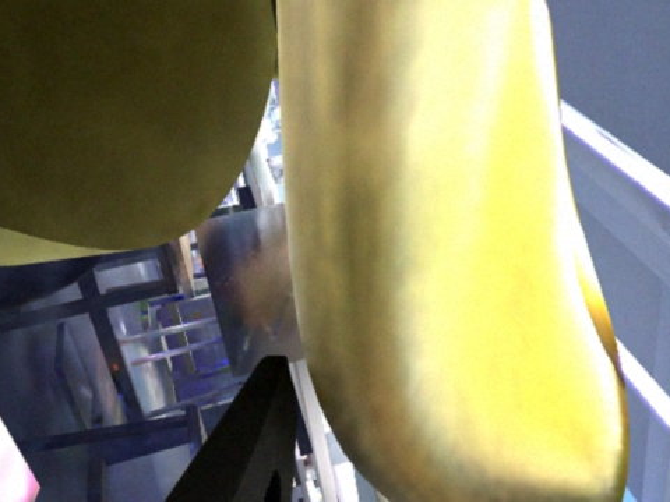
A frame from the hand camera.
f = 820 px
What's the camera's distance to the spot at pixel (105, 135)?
158mm
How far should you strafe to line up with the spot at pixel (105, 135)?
left: 71mm
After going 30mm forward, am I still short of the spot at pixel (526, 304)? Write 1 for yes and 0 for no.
1
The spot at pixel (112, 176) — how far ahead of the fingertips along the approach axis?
52mm
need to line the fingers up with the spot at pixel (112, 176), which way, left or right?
left
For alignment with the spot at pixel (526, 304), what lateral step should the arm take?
right: 17mm
